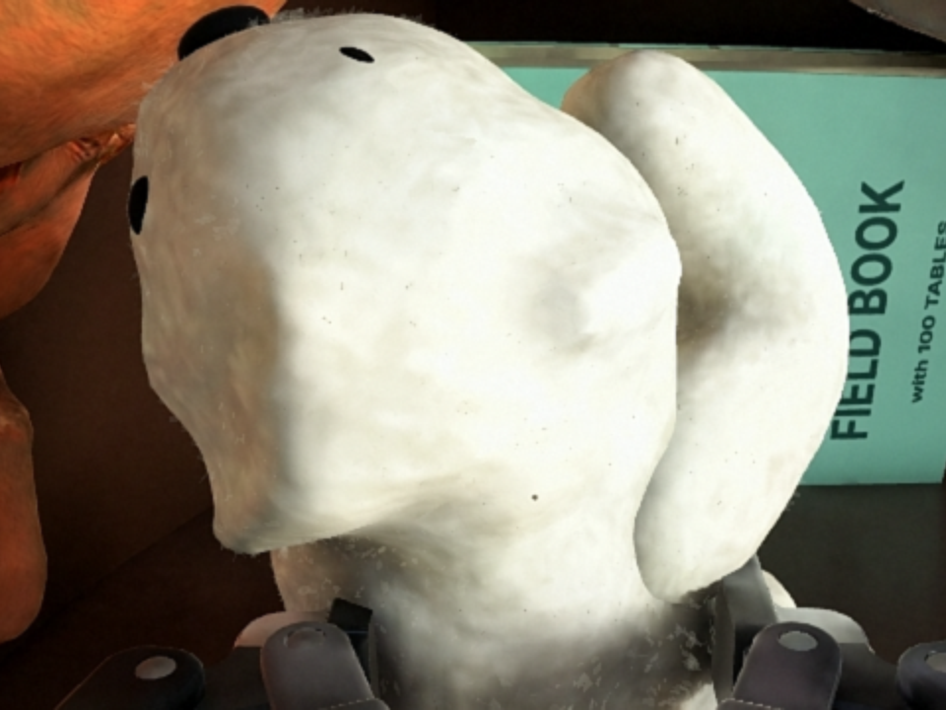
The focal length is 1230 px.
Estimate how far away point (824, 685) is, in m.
0.16
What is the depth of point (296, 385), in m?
0.14
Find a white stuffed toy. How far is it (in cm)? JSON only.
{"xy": [383, 359], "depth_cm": 14.0}
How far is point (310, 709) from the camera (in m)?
0.15
